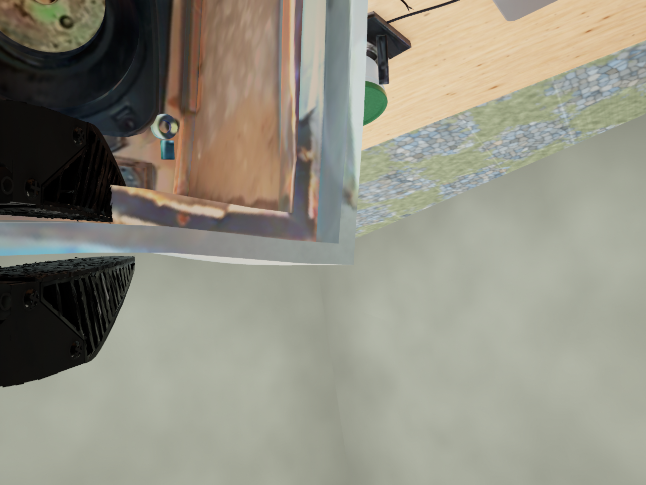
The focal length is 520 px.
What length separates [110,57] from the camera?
0.293 metres

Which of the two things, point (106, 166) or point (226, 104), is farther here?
point (226, 104)

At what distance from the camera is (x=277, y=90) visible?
238 millimetres

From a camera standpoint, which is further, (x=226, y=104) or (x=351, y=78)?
(x=226, y=104)

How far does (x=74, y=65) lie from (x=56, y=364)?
0.668 ft

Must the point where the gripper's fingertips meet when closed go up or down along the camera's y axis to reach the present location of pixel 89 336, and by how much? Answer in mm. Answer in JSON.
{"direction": "down", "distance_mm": 27}

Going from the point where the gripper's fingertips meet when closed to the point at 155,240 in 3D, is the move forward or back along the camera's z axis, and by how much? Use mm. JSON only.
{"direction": "back", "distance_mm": 38}

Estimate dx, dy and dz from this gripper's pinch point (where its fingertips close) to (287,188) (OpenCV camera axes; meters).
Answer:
(0.061, -0.022, 0.016)

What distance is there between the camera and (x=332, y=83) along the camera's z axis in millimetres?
203

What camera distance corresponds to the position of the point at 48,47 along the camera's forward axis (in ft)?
0.854

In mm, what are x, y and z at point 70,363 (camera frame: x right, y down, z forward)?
(-68, 32, 140)

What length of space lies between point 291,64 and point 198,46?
0.159m

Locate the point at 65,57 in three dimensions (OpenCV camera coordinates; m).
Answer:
(-0.136, -0.098, 0.277)

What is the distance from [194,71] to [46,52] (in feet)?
0.306

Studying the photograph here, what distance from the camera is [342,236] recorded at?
0.202m

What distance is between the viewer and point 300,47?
199 millimetres

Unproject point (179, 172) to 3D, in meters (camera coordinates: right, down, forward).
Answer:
(-0.092, -0.045, 0.335)

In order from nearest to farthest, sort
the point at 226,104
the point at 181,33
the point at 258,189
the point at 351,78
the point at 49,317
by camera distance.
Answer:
1. the point at 49,317
2. the point at 351,78
3. the point at 258,189
4. the point at 226,104
5. the point at 181,33

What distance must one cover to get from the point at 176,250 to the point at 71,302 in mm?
33

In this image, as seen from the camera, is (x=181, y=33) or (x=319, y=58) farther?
(x=181, y=33)

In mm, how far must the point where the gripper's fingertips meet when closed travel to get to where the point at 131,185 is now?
142

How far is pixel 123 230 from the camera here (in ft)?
0.499

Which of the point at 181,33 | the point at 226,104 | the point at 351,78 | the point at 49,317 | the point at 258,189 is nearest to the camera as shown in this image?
the point at 49,317

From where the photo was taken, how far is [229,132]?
0.288m

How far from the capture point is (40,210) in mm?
131

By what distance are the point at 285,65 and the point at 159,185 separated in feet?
0.525

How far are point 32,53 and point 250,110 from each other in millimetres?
114
